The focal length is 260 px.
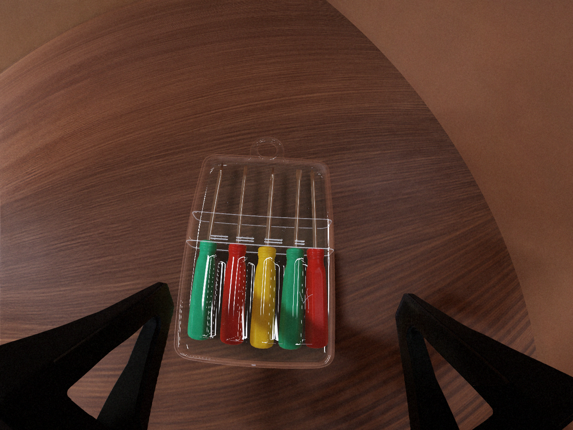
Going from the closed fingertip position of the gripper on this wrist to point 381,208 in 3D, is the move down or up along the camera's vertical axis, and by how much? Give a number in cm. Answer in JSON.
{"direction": "up", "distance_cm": 3.9}

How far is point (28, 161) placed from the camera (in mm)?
150

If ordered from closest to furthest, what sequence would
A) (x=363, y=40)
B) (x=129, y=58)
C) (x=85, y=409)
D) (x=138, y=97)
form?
(x=85, y=409) < (x=138, y=97) < (x=129, y=58) < (x=363, y=40)

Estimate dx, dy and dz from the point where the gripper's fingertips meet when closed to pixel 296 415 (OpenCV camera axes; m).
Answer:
(0.005, 0.070, 0.011)

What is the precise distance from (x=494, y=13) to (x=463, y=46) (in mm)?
42

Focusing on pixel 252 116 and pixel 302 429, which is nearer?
pixel 302 429

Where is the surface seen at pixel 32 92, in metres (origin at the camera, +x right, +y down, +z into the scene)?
(-0.337, -0.163, 0.189)

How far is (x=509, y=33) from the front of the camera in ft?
0.303

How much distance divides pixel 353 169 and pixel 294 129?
0.050 meters

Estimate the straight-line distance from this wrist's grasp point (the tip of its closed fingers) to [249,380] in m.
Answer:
0.056

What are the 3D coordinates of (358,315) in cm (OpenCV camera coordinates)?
(3.9, 5.5, 12.9)

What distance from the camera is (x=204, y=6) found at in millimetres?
259

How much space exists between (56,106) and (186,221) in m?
0.226

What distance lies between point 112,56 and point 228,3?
0.174 meters

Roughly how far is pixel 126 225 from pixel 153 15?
329 mm

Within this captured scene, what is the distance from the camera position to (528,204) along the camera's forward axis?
0.126m

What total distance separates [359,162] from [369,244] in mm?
58

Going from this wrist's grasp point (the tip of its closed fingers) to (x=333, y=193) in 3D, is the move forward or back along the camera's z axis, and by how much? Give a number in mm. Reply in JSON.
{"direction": "forward", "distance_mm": 62}

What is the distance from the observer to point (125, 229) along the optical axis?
137mm

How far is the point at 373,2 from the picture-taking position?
20.6 cm

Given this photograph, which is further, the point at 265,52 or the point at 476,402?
the point at 265,52

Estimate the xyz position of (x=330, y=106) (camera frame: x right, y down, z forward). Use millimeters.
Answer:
(35, -86, 187)

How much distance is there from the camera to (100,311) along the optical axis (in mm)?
58

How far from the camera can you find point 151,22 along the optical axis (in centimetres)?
24.2

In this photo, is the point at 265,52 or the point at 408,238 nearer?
the point at 408,238

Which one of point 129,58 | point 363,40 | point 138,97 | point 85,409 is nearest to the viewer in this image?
point 85,409

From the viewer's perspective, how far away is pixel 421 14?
0.518 feet
